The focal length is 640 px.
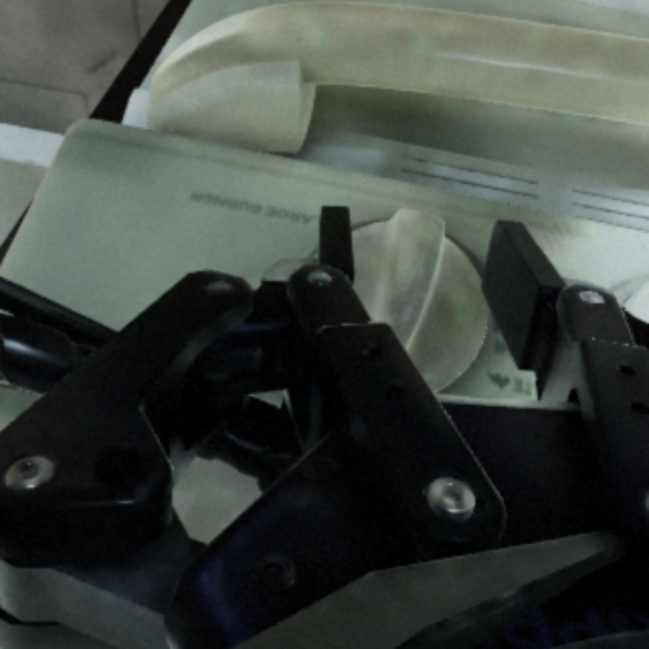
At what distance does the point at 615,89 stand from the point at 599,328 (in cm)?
10.6

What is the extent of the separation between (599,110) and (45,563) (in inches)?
7.32

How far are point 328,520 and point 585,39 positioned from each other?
17.7 centimetres

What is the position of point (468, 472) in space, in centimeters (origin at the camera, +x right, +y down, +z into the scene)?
(1.7, 1.7, 7.9)

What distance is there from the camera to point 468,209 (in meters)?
0.209

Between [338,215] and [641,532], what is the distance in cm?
10.0

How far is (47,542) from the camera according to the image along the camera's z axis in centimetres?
7.7

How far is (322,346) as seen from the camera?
0.333ft

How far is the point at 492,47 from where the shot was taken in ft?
0.608

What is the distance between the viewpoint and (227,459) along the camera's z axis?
0.452ft

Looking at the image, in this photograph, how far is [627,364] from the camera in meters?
0.099

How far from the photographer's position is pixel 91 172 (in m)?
0.203

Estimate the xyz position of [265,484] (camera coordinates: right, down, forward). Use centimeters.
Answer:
(-1.2, 3.2, 14.0)

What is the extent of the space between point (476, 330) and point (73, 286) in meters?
0.117

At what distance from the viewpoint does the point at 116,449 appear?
0.082m

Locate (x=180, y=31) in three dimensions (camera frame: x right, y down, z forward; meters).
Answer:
(-0.058, -0.119, 0.247)

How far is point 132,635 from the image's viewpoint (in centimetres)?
7.9
